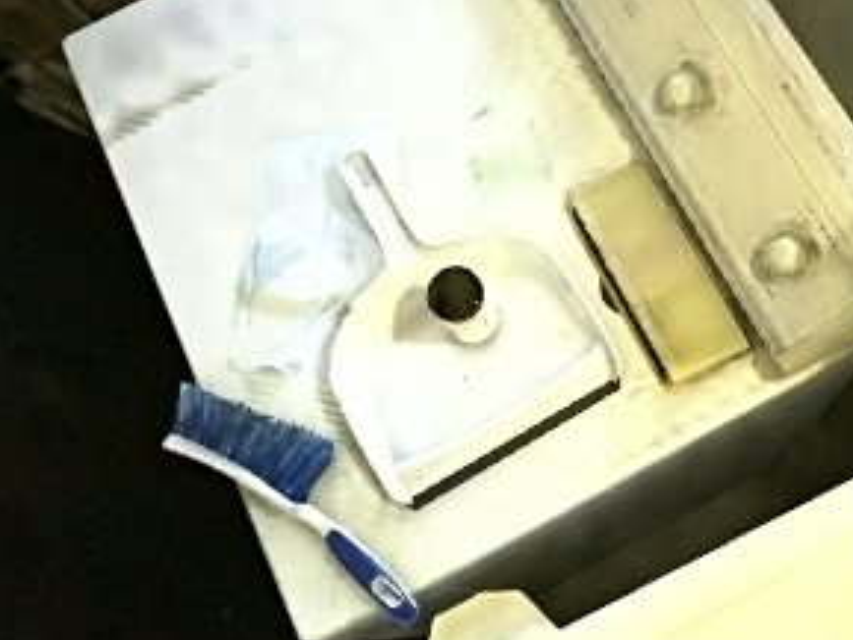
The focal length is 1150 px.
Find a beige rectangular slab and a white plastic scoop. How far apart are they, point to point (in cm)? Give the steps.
Beige rectangular slab: pixel (683, 322), depth ≈ 109.1 cm
White plastic scoop: pixel (426, 437), depth ≈ 109.3 cm
Gap in the image plane ≈ 26.8 cm
Depth gap = 109.3 − 109.1 = 0.2 cm
Straight-line distance = √(gap in the image plane² + depth gap²) = √(26.8² + 0.2²) = 26.8 cm
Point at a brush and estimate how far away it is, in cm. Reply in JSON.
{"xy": [222, 437], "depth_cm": 107.9}
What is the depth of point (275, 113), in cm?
123.1
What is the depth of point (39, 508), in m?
2.07
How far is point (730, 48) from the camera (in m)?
1.04
